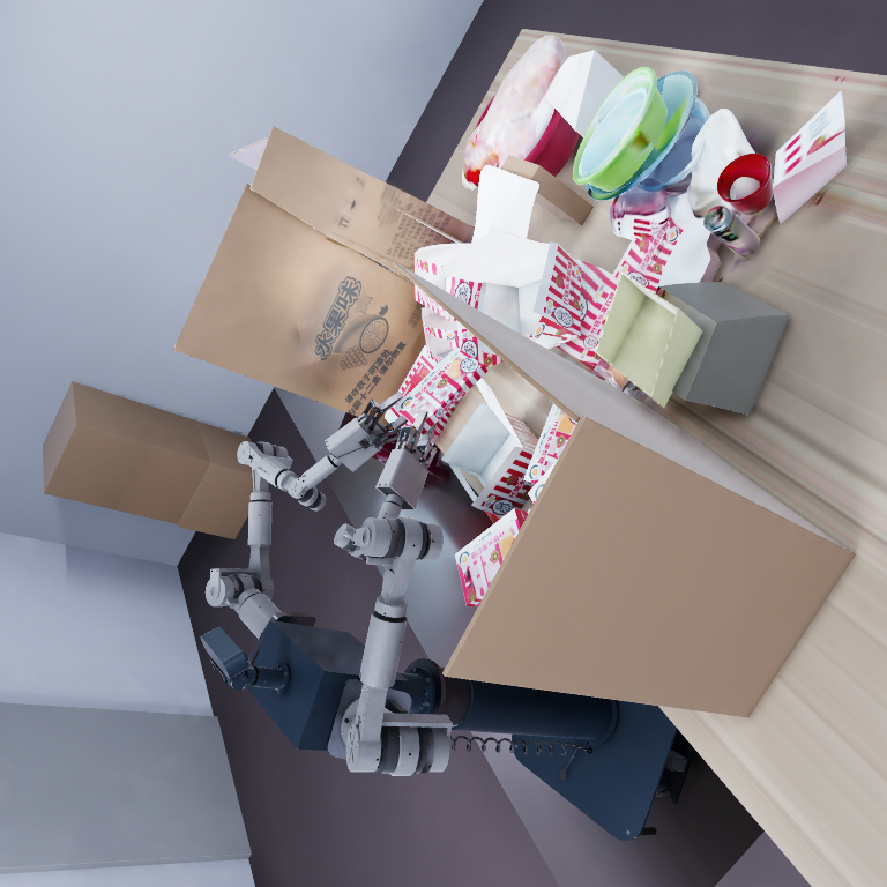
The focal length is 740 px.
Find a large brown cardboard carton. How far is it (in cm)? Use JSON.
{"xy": [723, 567], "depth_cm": 114.7}
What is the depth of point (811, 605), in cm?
132.7
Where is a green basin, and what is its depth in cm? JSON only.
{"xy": [623, 161], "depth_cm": 170.2}
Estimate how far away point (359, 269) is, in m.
2.209
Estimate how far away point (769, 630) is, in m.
1.292
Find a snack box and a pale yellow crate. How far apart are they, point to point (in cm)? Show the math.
Snack box: at (460, 364), depth ≈ 167.7 cm
Pale yellow crate: at (646, 342), depth ≈ 162.8 cm
Gap across the image ≈ 41.0 cm
Depth gap = 167.7 - 162.8 = 4.9 cm
Total distance = √(gap across the image² + depth gap²) = √(41.0² + 4.9²) = 41.3 cm
